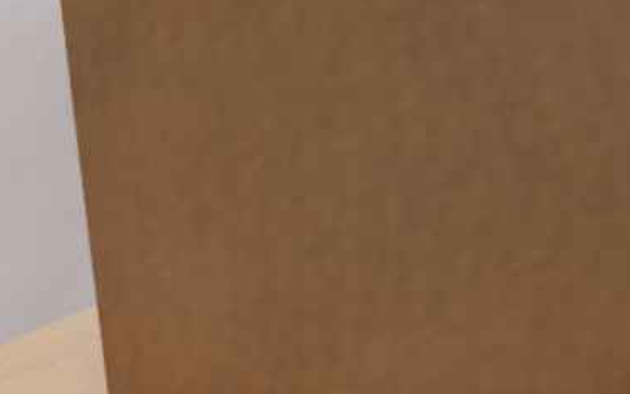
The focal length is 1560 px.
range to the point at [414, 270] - 0.29 m.
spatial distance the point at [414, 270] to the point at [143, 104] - 0.07 m.
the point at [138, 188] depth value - 0.32 m.
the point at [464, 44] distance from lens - 0.27 m.
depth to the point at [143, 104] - 0.31 m.
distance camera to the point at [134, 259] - 0.32 m.
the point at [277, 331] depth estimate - 0.31 m.
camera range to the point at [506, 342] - 0.28 m.
